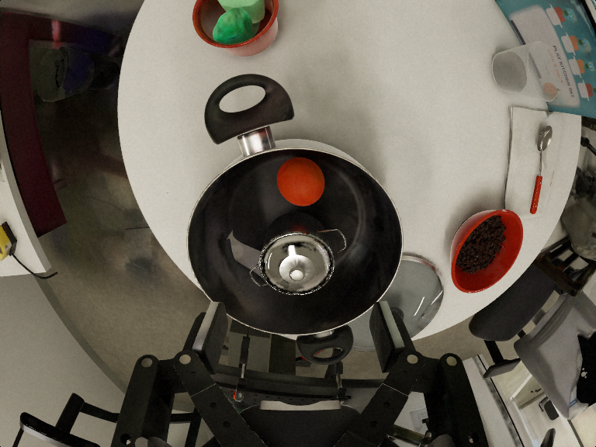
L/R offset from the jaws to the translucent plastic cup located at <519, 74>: right 30 centimetres
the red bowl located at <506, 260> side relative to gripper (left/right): right
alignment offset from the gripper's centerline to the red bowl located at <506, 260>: right 39 centimetres; down 11 centimetres
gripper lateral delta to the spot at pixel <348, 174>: right 7 centimetres
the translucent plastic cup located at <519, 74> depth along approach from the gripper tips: 15 centimetres
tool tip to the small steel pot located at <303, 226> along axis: 17 centimetres
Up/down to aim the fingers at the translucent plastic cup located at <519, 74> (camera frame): up
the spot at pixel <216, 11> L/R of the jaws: left
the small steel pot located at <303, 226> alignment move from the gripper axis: right 1 centimetre; down 3 centimetres
